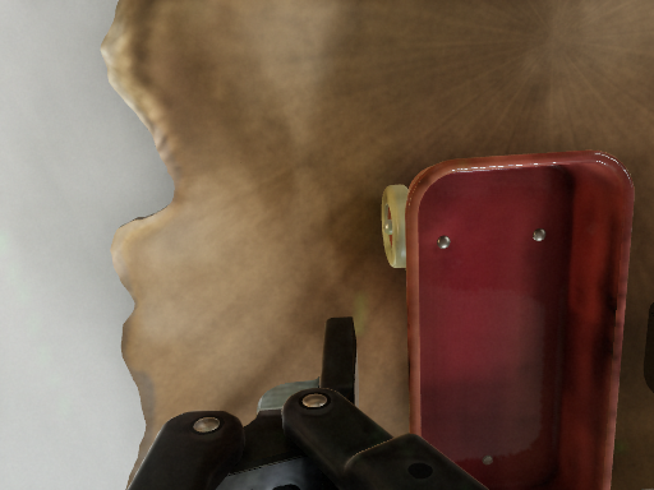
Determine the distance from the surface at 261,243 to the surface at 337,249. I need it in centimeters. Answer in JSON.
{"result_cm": 2.3}

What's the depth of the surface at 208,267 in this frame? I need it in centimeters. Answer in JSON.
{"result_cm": 16.2}

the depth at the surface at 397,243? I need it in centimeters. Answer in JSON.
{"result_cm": 16.1}

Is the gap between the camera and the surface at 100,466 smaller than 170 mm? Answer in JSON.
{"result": false}

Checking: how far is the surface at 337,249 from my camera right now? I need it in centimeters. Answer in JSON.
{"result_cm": 18.0}

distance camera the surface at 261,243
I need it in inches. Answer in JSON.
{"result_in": 6.6}

